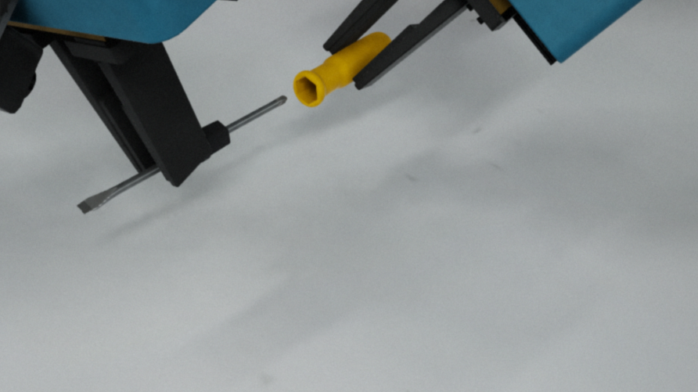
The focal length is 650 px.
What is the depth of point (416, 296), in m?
0.352
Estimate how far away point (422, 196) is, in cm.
41.1
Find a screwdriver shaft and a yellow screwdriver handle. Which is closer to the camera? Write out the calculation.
Screwdriver shaft: at (218, 133), depth ≈ 29.3 cm
Yellow screwdriver handle: at (311, 82), depth ≈ 34.7 cm
Comparison: 29.3 < 34.7
Answer: screwdriver shaft
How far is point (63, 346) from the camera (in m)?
0.300
